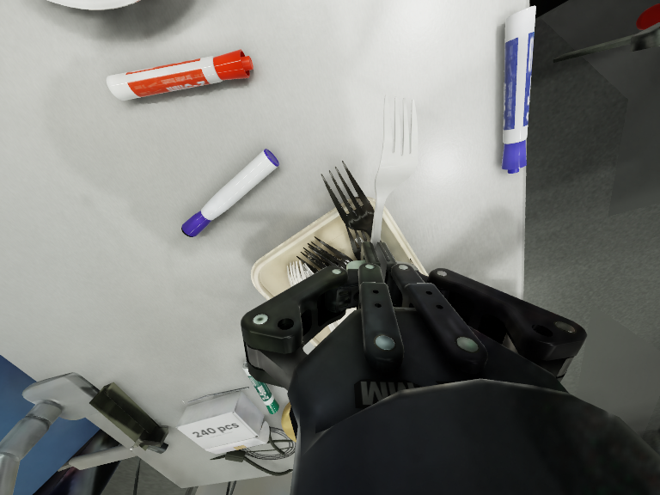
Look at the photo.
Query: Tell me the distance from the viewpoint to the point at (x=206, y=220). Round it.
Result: 10 in.
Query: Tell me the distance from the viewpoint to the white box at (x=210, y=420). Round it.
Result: 15 in.
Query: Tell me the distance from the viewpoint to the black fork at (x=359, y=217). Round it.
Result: 8 in.
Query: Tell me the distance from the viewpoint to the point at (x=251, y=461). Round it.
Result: 19 in.
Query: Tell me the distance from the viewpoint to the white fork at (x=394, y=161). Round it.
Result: 5 in.
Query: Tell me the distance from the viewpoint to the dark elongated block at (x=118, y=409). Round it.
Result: 16 in.
